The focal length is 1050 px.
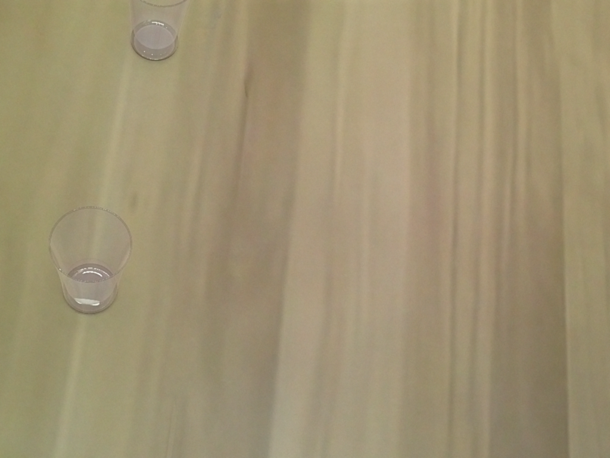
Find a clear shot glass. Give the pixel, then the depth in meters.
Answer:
[84, 256], 0.466 meters

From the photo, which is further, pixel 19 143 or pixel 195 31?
pixel 195 31

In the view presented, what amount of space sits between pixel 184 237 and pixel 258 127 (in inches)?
2.81

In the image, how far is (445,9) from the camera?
57.6cm

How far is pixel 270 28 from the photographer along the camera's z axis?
0.549 meters

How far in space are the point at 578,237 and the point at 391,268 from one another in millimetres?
102

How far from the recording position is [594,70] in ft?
1.898

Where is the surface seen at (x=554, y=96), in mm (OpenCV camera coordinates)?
(135, -72, 566)

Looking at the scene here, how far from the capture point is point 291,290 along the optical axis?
0.493 m

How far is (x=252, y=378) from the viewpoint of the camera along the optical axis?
472 mm

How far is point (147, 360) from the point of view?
1.531ft

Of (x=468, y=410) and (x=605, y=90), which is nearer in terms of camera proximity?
(x=468, y=410)

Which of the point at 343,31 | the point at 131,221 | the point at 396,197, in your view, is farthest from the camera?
the point at 343,31

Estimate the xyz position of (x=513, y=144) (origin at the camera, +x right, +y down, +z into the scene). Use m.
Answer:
(0.109, -0.044, 0.549)

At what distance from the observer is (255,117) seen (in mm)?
526

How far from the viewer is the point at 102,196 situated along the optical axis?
1.619 feet

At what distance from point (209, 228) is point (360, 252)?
73 millimetres
